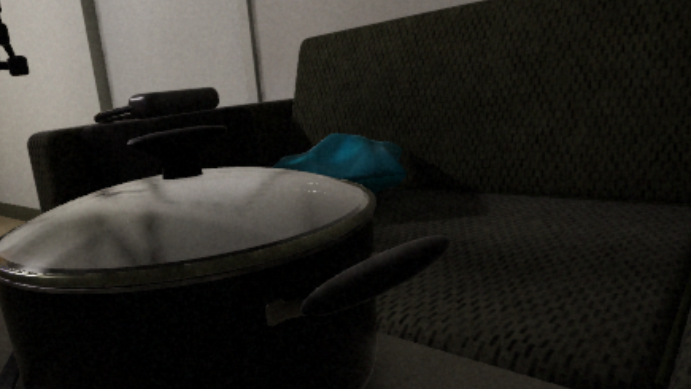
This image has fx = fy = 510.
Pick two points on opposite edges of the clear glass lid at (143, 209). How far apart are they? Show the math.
Physical size ≈ 19.4 cm
Edge pixels: (6, 232), (335, 177)
Apparent size = √((335 - 6)² + (232 - 177)²) = 334 px
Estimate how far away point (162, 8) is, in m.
1.899
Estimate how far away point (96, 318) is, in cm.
21.5
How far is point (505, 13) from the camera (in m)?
0.903
